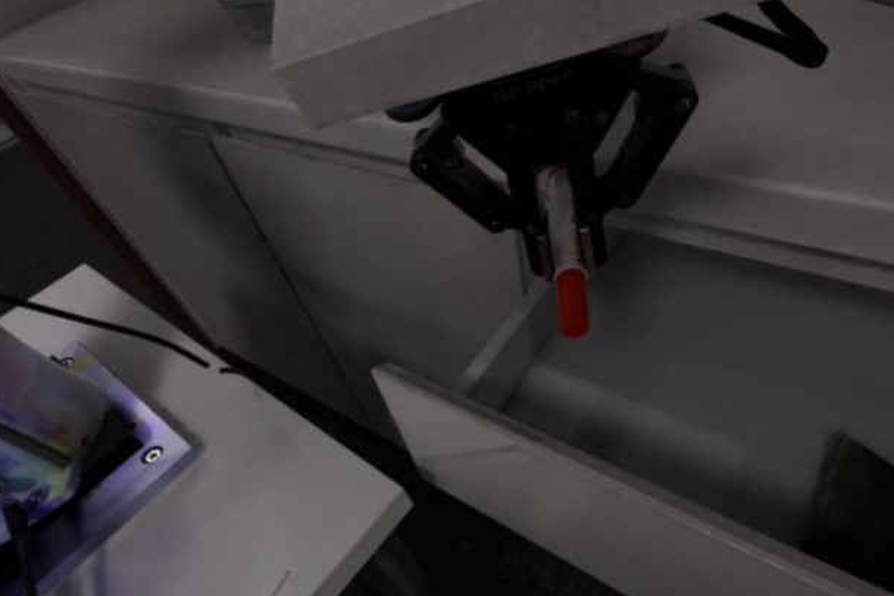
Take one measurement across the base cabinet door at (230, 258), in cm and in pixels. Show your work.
True size ~ 74.4 cm
Edges: (107, 110), (374, 432)
Size in the image = sqrt((374 - 107)**2 + (432 - 110)**2) = 418 px
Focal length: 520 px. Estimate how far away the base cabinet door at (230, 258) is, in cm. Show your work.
Distance from the camera = focal length * true size / size in the image = 520 * 74.4 / 418 = 92.6 cm
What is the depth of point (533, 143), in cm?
23.2
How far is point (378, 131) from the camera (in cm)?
47.2
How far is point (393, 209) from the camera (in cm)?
54.7
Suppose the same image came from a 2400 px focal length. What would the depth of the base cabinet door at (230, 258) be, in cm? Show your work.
Distance from the camera = focal length * true size / size in the image = 2400 * 74.4 / 418 = 427.2 cm
